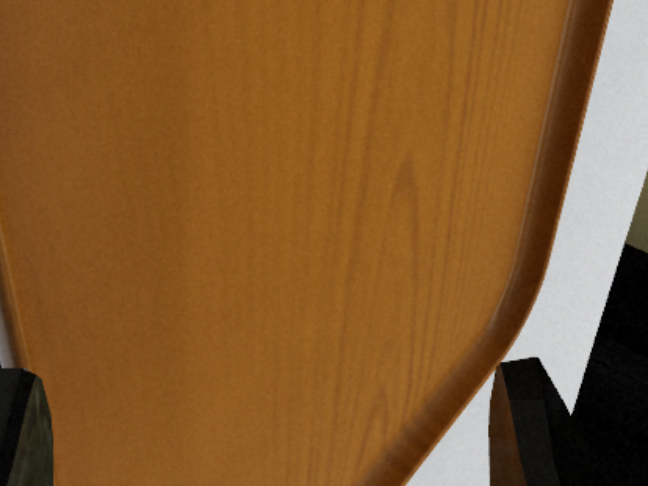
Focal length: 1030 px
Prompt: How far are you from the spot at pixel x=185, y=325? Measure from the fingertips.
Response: I'd put it at 0.110 meters.

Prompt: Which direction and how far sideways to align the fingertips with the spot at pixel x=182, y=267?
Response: It's 0.021 meters left.

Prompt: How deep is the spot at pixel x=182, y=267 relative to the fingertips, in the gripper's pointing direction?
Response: 0.084 meters or so.

